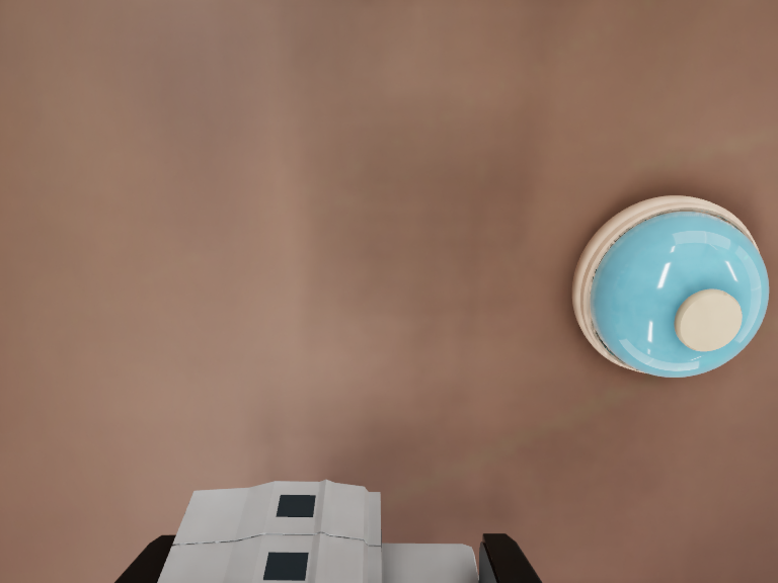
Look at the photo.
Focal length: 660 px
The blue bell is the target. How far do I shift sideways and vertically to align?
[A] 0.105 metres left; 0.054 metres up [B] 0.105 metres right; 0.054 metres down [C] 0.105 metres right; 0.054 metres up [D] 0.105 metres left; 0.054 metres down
C
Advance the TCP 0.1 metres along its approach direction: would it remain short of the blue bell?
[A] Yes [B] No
B
